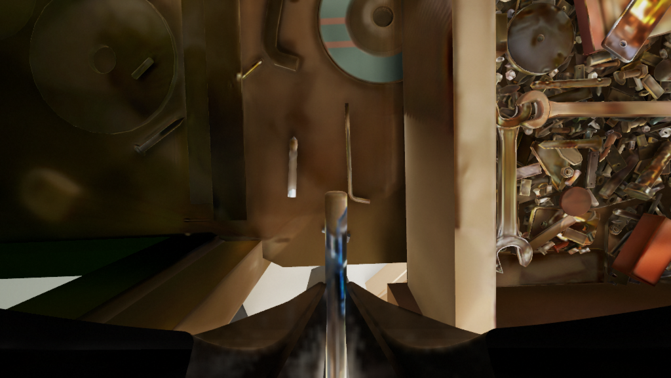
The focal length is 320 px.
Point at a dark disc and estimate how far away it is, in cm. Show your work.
Location: (530, 59)
Endpoints: (537, 75), (542, 2)
Span in pixels = √((542 - 537)² + (75 - 2)²) = 73 px
True span ≈ 4.6 cm
Depth = focal length × true span / span in pixels = 320 × 4.6 / 73 = 20.2 cm
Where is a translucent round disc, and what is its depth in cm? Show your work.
Location: (78, 41)
Endpoints: (30, 66), (178, 66)
Span in pixels = 178 - 30 = 148 px
True span ≈ 11.9 cm
Depth = focal length × true span / span in pixels = 320 × 11.9 / 148 = 25.7 cm
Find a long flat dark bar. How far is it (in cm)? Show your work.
Location: (226, 153)
Endpoints: (186, 111), (243, 109)
Span in pixels = √((243 - 186)² + (111 - 109)²) = 57 px
True span ≈ 4.8 cm
Depth = focal length × true span / span in pixels = 320 × 4.8 / 57 = 26.9 cm
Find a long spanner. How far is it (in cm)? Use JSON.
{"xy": [584, 109], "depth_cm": 20.6}
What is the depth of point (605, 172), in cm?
22.7
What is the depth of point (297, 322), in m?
0.048
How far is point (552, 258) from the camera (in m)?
0.240
